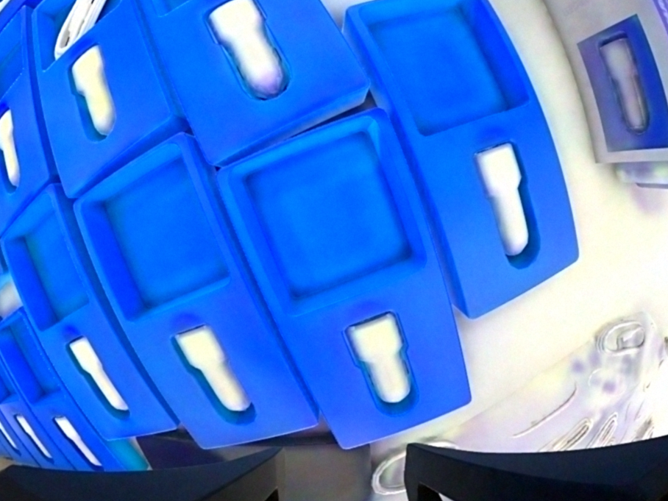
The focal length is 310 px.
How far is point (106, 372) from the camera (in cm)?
14.3
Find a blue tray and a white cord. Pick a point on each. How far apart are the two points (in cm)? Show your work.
Blue tray: pixel (310, 253), depth ≈ 15.3 cm
White cord: pixel (76, 17), depth ≈ 11.6 cm
Gap across the image ≈ 22.0 cm
Depth gap = 15.3 - 11.6 = 3.7 cm
Straight-line distance = √(gap across the image² + depth gap²) = √(22.0² + 3.7²) = 22.3 cm
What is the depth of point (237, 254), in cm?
13.5
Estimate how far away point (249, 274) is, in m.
0.142
